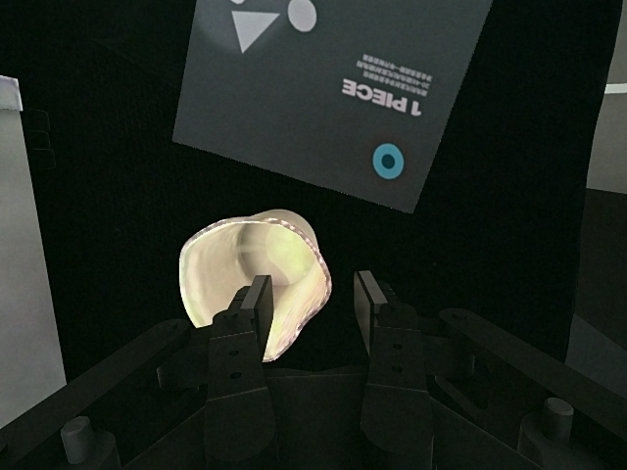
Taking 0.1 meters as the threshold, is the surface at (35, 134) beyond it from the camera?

yes

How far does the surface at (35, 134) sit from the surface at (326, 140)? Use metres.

approx. 0.203 meters

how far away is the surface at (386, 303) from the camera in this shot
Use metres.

approx. 0.117 meters

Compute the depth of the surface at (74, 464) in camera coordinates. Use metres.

approx. 0.067 meters

